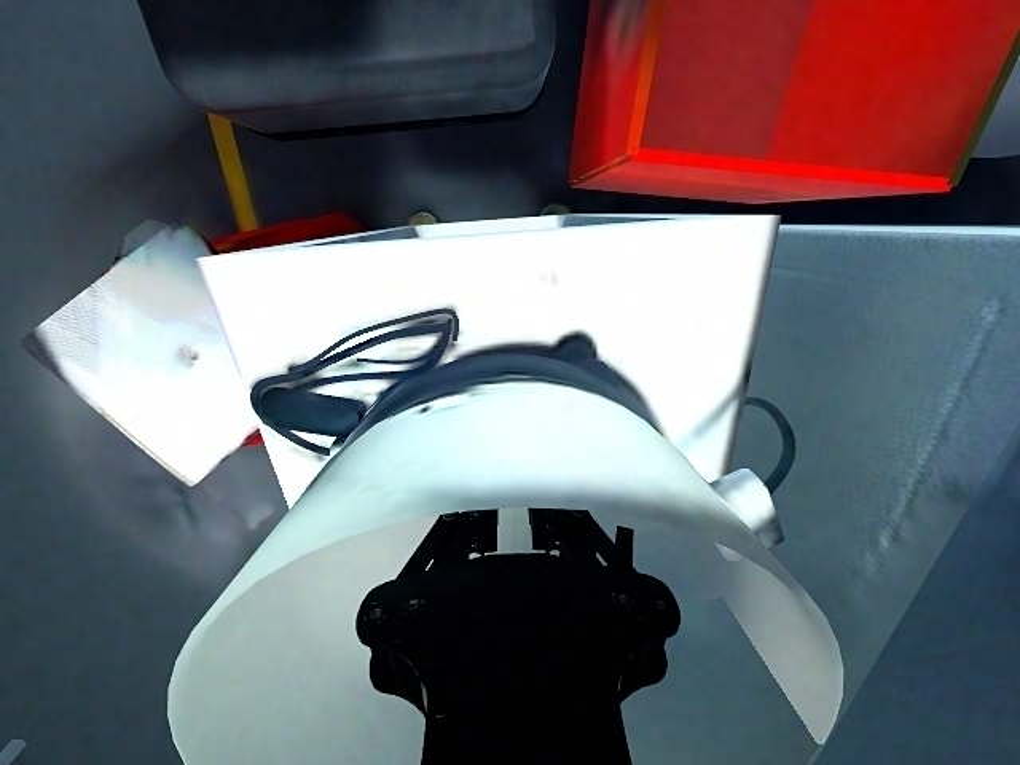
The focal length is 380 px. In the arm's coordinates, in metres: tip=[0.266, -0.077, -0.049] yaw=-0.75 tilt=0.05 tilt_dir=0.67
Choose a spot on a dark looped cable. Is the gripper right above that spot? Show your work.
Dark looped cable: at (322, 413)
Going straight down, the gripper lands at: (511, 465)
Offset right in the image ≈ -0.120 m
Offset up in the image ≈ -0.004 m
Image right, in the arm's axes = (cos(yaw), sin(yaw)) = (cos(-0.75), sin(-0.75)) = (0.732, -0.682)
Image up, in the arm's axes = (-sin(yaw), cos(yaw)) = (0.682, 0.732)
Move = offset right * image right + offset up * image up = -0.120 * (0.732, -0.682) + (-0.004) * (0.682, 0.732) = (-0.091, 0.079) m
New position = tip + move = (0.266, -0.077) + (-0.091, 0.079) = (0.175, 0.002) m
Distance to move = sqrt((-0.091)^2 + 0.079^2) = 0.121 m
Lined up (within 0.02 m)? 0.121 >= 0.02, so no
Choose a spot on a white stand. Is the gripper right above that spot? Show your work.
White stand: at (692, 335)
Going straight down, the gripper lands at: (511, 465)
Offset right in the image ≈ 0.124 m
Offset up in the image ≈ 0.037 m
Image right, in the arm's axes = (cos(yaw), sin(yaw)) = (cos(-0.75), sin(-0.75)) = (0.732, -0.682)
Image up, in the arm's axes = (-sin(yaw), cos(yaw)) = (0.682, 0.732)
Move = offset right * image right + offset up * image up = 0.124 * (0.732, -0.682) + 0.037 * (0.682, 0.732) = (0.116, -0.057) m
New position = tip + move = (0.266, -0.077) + (0.116, -0.057) = (0.382, -0.134) m
Distance to move = sqrt(0.116^2 + (-0.057)^2) = 0.129 m
Lined up (within 0.02 m)? 0.129 >= 0.02, so no
